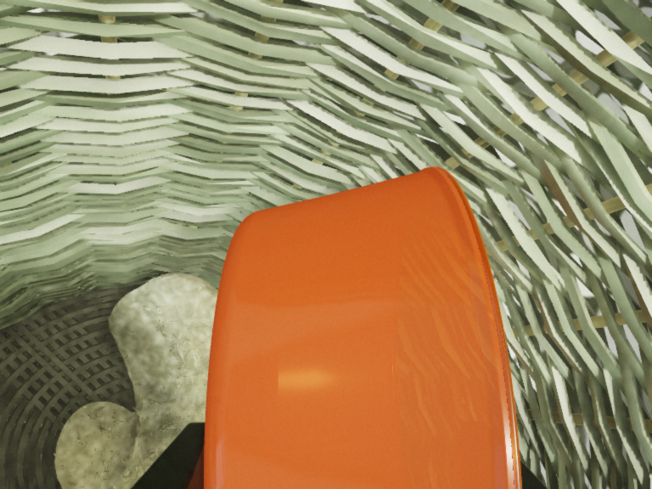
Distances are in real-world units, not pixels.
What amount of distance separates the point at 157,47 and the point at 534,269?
11.3cm

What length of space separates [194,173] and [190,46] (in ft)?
0.18

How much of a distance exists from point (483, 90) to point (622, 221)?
0.31 m

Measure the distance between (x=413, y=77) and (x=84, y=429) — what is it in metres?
0.19

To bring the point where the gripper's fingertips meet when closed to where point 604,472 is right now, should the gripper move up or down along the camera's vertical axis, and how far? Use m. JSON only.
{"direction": "down", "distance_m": 0.026}

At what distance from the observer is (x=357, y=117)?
136mm

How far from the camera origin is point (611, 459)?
0.472 ft

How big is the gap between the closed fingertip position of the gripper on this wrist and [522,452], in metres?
0.10

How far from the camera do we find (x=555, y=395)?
6.00 inches

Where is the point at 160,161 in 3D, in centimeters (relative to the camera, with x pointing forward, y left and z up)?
(15.9, 5.1, 2.6)

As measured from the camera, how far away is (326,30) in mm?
114

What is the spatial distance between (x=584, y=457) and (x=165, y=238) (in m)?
0.17

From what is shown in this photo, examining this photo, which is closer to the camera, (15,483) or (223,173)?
(223,173)

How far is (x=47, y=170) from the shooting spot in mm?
143

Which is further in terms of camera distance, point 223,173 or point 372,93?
point 223,173

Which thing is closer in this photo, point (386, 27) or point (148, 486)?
point (148, 486)

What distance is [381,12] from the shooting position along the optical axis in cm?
10.6

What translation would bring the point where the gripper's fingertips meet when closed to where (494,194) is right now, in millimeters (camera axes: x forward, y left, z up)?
(41, -45, 51)

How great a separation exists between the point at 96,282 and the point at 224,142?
0.431ft

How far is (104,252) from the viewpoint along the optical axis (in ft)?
0.69

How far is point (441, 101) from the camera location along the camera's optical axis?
4.93 inches

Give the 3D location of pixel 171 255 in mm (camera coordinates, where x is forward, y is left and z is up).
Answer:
(225, 68, -5)

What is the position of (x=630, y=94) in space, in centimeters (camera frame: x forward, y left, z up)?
(10.4, -6.2, 3.0)

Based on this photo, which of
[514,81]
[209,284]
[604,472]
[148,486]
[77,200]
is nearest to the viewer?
[148,486]

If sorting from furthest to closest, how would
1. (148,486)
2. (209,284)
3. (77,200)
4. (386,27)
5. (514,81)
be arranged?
(514,81), (209,284), (77,200), (386,27), (148,486)

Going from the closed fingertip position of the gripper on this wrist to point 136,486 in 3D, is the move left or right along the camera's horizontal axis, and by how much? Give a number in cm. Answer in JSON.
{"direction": "left", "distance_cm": 2.9}

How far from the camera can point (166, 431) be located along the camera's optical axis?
22.4 centimetres
